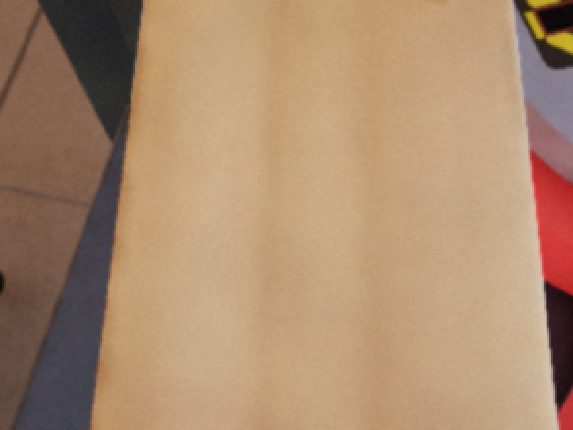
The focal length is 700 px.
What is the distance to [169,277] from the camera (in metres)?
0.10

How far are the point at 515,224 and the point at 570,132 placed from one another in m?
0.09

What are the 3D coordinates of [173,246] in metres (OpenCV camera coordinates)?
(-0.016, 0.005, 0.102)

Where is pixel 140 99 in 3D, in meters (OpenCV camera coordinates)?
(-0.022, -0.018, 0.112)

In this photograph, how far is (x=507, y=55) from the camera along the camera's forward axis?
0.368ft

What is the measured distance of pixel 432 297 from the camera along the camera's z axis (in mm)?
97

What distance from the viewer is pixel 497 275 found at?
98 millimetres

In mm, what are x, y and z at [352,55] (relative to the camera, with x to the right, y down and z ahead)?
(11, -26, 113)

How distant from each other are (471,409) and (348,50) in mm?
59

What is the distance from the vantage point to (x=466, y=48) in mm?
113

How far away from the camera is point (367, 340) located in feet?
0.31

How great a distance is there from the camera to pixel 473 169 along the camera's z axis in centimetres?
10.4

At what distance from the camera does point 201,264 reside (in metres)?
0.10

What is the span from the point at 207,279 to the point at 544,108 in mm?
115

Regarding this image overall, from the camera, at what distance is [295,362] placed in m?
0.09
